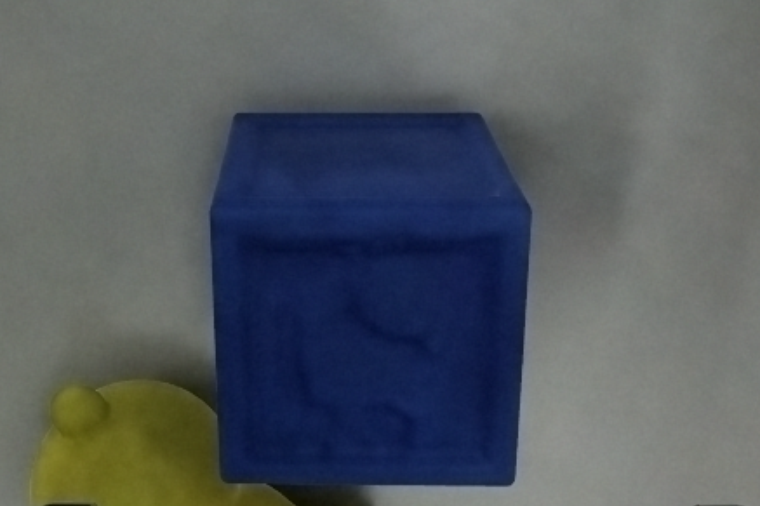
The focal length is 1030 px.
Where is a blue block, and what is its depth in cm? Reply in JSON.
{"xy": [399, 350], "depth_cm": 17.7}
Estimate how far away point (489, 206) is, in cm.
16.7
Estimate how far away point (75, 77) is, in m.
0.218
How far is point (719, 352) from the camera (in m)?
0.236
